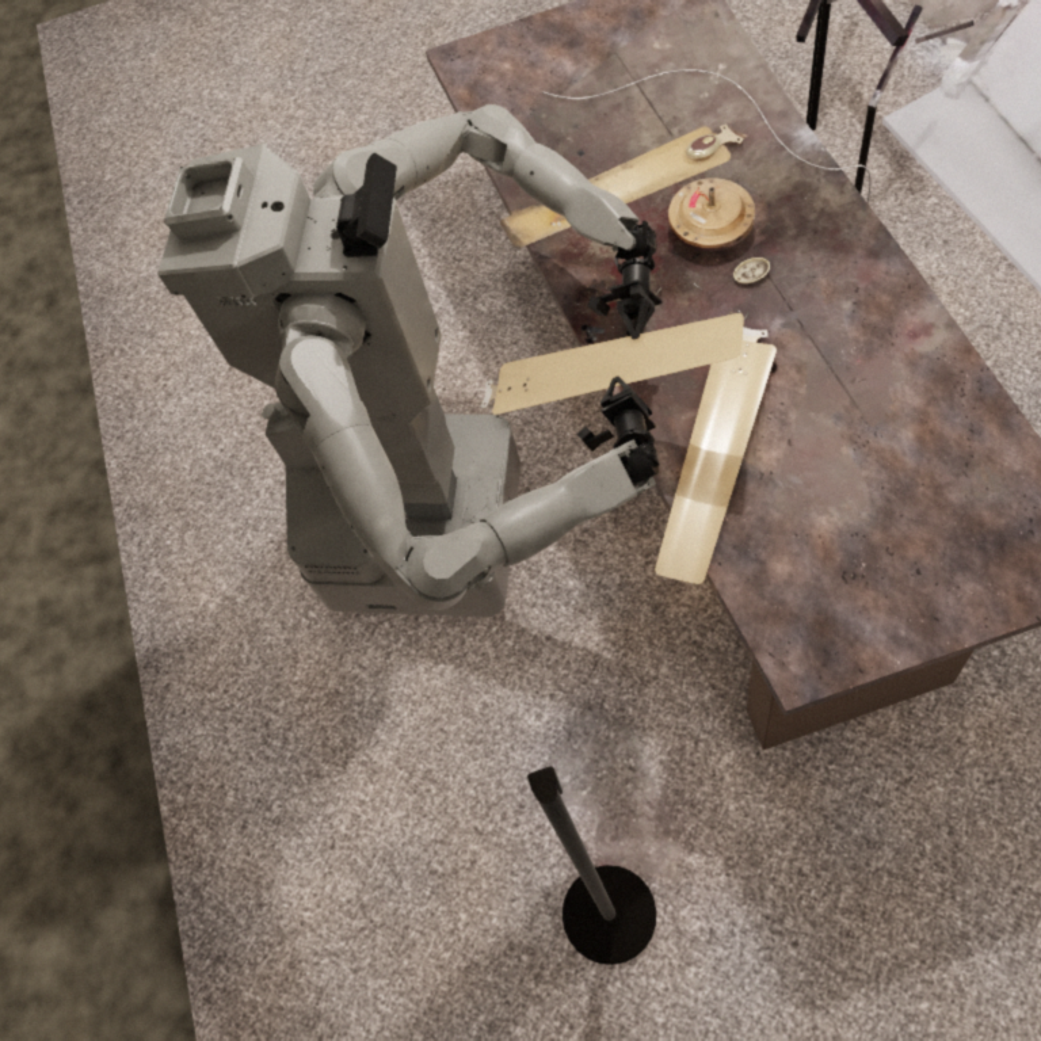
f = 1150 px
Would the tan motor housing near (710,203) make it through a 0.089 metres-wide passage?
no
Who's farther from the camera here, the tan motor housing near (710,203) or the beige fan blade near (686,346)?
the tan motor housing
